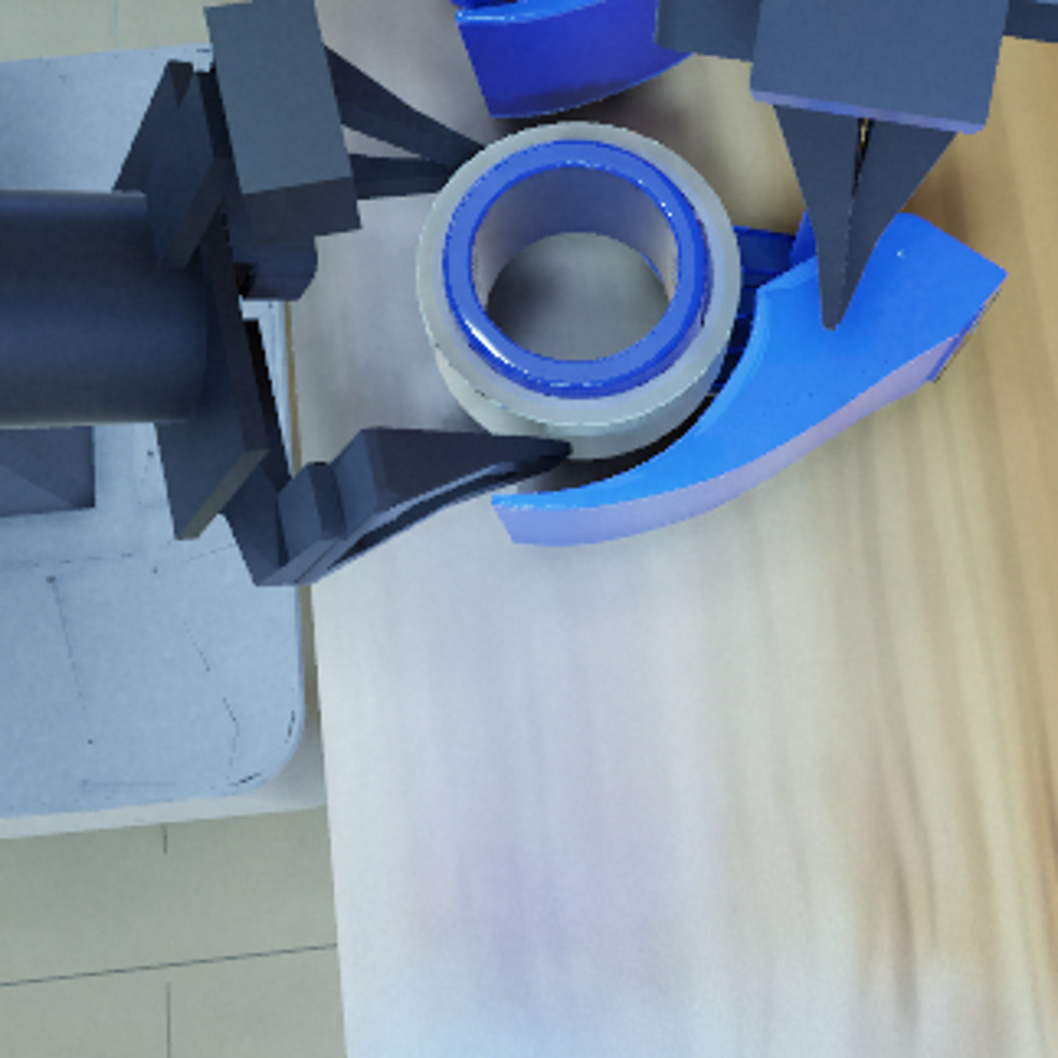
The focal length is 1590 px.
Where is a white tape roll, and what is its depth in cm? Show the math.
Location: (610, 427)
Edge pixels: (419, 236), (730, 335)
Span in pixels = sqrt((730 - 419)^2 + (335 - 236)^2) = 326 px
Real span ≈ 9.0 cm
Depth = focal length * real span / span in pixels = 1590 * 9.0 / 326 = 43.9 cm
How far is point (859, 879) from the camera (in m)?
0.457
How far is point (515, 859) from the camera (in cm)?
45.9
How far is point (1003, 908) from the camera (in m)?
0.455
